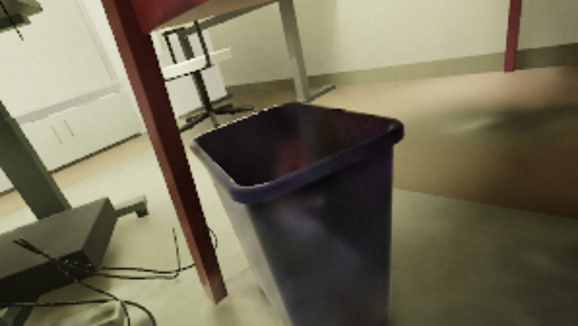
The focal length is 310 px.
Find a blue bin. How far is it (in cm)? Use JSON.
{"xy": [315, 204], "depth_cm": 39.9}
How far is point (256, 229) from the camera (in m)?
0.408
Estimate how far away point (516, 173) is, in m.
0.879
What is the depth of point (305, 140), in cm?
67.3
